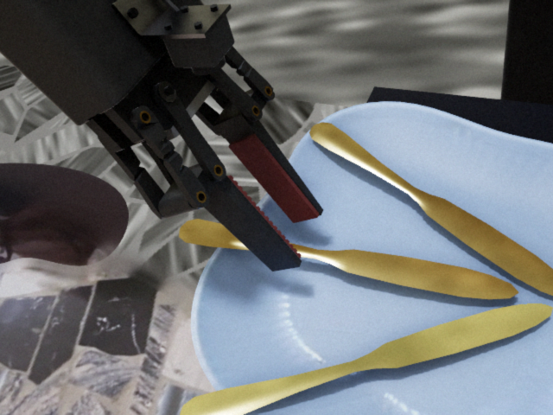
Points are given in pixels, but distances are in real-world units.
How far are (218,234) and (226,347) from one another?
0.078 meters

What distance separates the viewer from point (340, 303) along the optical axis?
340 mm

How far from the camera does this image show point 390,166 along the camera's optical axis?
40.3cm

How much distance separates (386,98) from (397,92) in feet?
0.036

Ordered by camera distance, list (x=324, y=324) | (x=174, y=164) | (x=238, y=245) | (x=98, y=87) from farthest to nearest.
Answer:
1. (x=238, y=245)
2. (x=324, y=324)
3. (x=174, y=164)
4. (x=98, y=87)

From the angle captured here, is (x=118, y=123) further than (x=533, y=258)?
No

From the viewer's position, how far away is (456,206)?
351 millimetres

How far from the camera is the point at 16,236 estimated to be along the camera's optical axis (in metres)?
1.438

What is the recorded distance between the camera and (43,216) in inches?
56.86

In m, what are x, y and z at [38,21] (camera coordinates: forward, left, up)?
(0.220, 0.095, 0.075)

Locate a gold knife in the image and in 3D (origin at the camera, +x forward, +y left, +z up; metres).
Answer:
(515, 259), at (0.321, -0.143, -0.031)

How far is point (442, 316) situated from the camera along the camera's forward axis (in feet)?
1.044

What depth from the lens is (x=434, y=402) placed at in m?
0.289

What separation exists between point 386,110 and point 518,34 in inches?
11.28

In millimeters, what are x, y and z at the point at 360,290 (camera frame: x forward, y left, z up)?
(343, -53, -53)

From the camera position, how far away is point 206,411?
0.944 ft

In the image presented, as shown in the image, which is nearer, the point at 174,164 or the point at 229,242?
the point at 174,164
